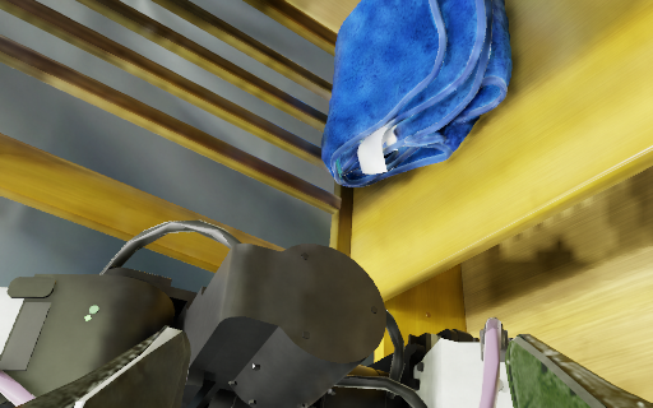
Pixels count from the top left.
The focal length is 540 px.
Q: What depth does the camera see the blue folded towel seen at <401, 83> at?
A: Estimated at 44 cm.
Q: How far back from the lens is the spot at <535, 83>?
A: Roughly 38 cm from the viewpoint.
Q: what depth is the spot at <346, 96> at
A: Its depth is about 50 cm.
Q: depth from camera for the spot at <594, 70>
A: Maybe 34 cm.
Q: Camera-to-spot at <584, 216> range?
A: Approximately 46 cm.
